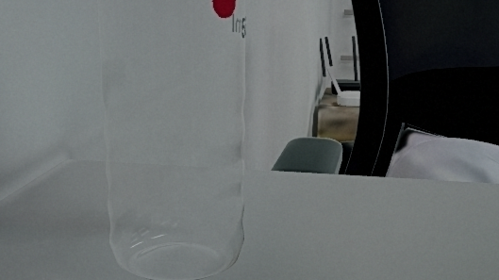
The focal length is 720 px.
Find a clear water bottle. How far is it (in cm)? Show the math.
Pixel: (194, 176)
Endpoints: (103, 101), (244, 101)
Size in the image = 244 − 103 = 141 px
Real size ≈ 6.1 cm
Distance = focal length × real size ÷ size in the image = 720 × 6.1 ÷ 141 = 31.1 cm
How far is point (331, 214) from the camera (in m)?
0.419
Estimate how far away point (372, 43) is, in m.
1.227
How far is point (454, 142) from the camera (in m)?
1.093
